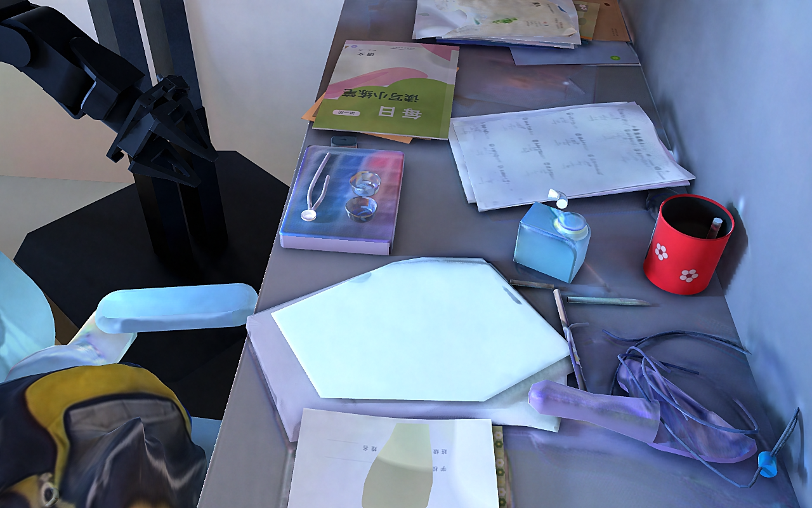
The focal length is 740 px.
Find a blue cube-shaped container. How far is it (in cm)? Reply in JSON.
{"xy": [541, 245], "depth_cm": 88.5}
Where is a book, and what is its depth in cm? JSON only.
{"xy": [408, 481], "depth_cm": 67.8}
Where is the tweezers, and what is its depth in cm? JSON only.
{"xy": [307, 214], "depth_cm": 94.7}
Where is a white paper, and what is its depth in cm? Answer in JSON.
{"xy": [434, 337], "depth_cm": 81.5}
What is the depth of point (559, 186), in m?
1.02
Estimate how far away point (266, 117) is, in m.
2.07
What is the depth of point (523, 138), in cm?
111.0
